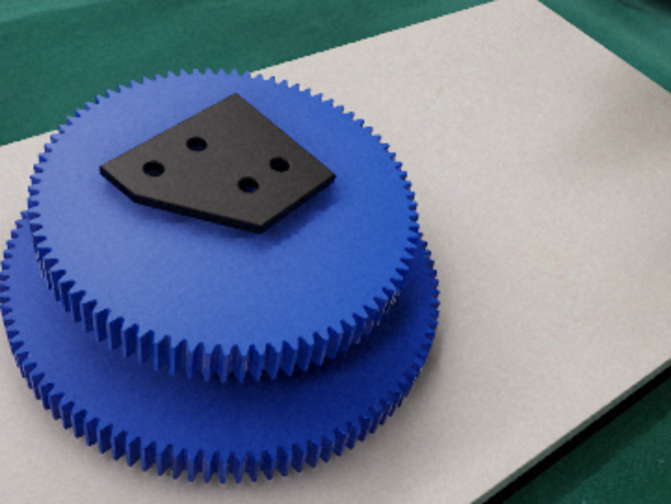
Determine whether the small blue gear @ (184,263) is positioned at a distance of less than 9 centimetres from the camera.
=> no
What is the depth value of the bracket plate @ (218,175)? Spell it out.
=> twenty-three centimetres
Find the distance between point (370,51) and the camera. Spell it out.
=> thirty-nine centimetres
